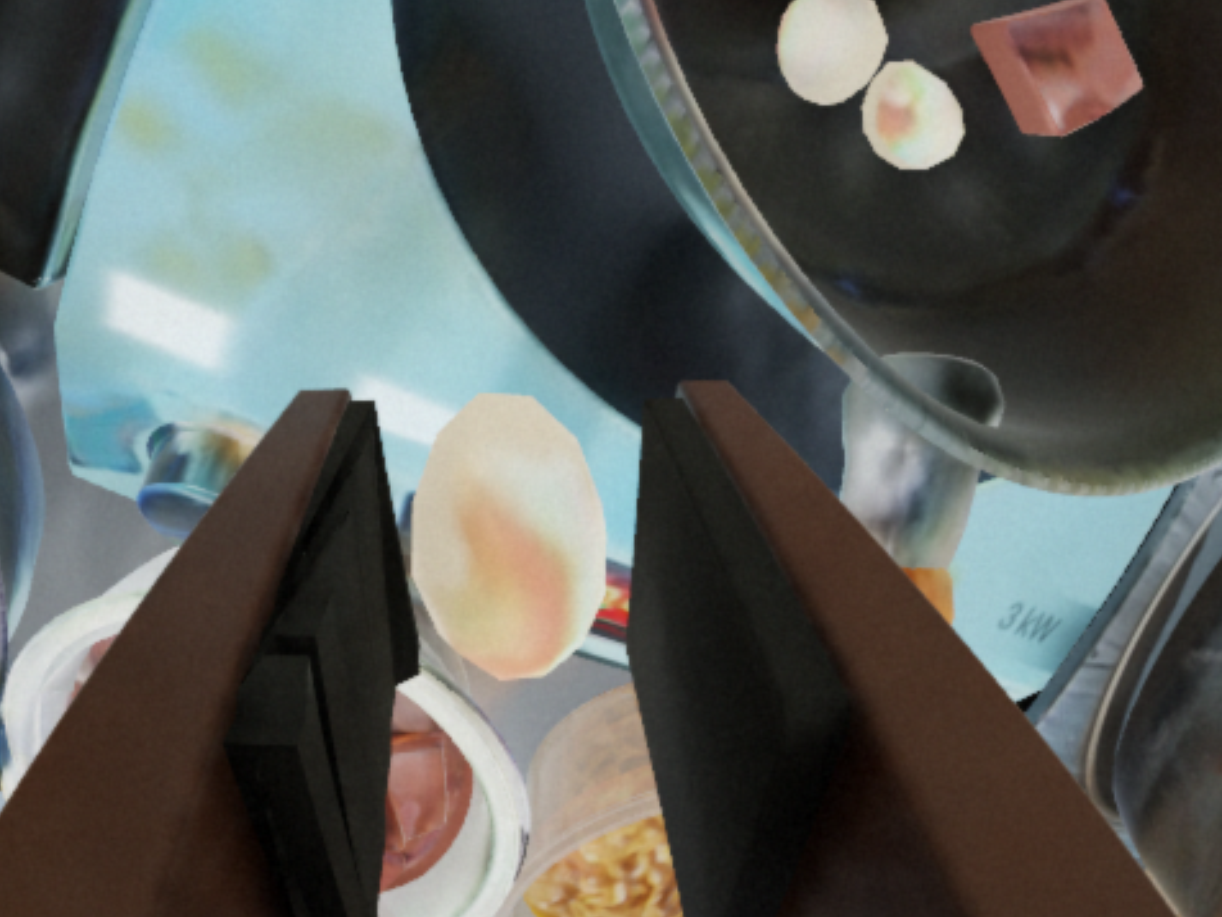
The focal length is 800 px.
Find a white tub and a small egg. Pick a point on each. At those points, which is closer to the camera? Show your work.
White tub: pixel (478, 869), depth: about 23.4 cm
Small egg: pixel (478, 484), depth: about 6.8 cm
Comparison: 6.8 < 23.4
Closer: small egg
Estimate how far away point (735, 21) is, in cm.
14.7
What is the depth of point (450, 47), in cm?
15.1
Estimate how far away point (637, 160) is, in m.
0.161
